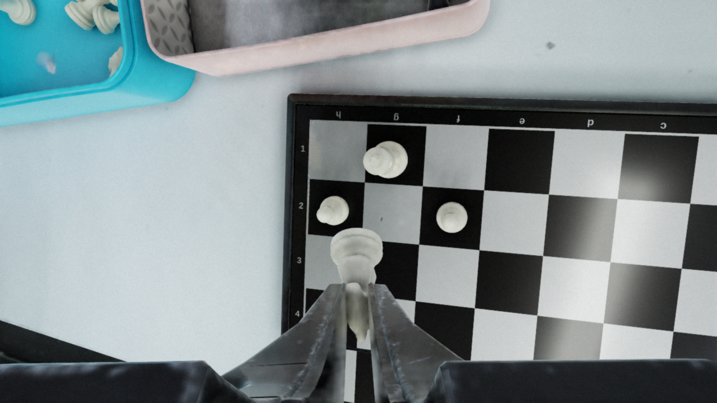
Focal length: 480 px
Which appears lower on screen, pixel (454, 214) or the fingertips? The fingertips.
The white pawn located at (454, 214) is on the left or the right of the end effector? Right.
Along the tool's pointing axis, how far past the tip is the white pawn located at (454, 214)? 79 mm.
